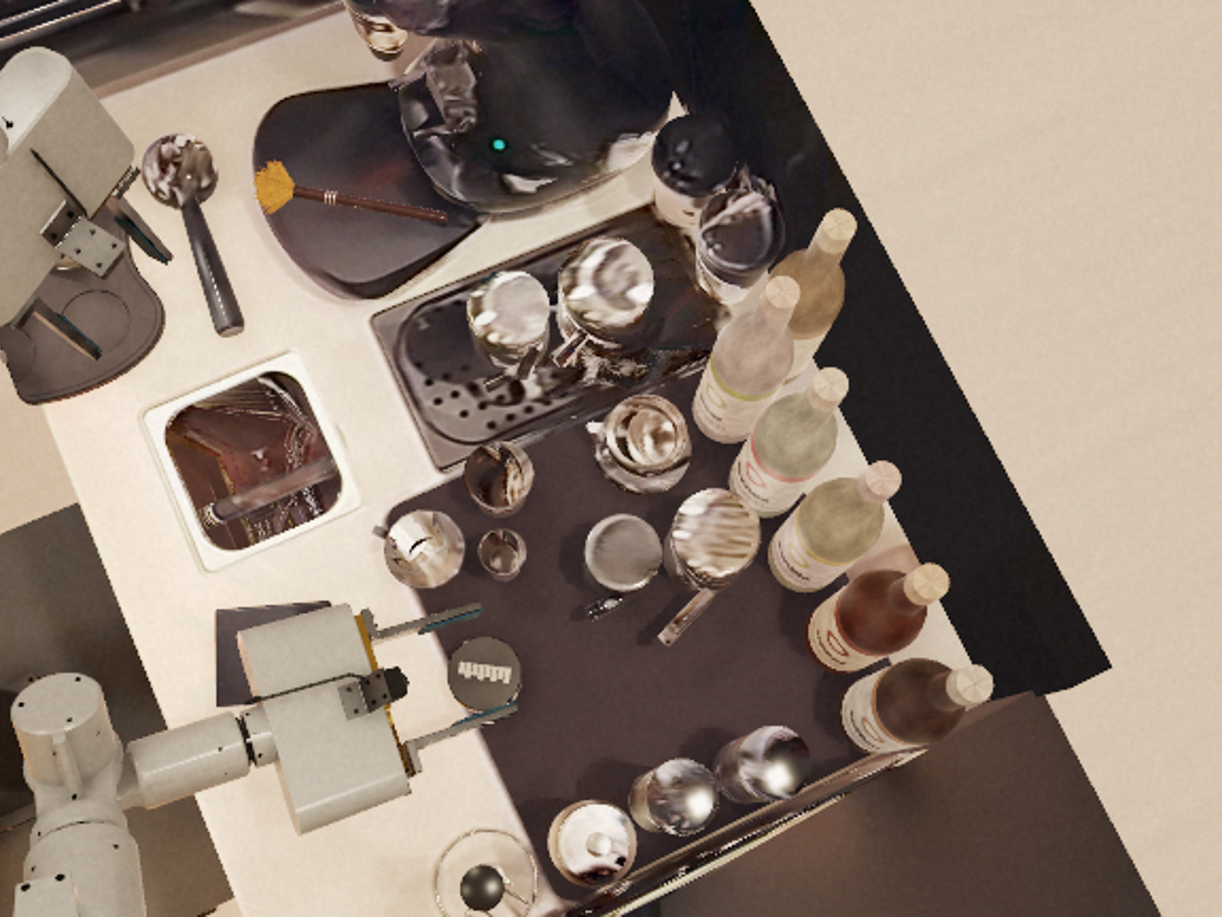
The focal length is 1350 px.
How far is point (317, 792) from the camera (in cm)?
101.9
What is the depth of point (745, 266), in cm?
121.4
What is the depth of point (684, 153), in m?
1.25
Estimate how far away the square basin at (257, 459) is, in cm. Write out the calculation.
Physical span ≈ 17.2 cm
Edge pixels: (220, 378), (286, 543)
Apparent span = √((286 - 220)² + (543 - 378)²) = 178 px
Distance = focal length · physical span / apparent span = 1350 · 17.2 / 178 = 130.4 cm
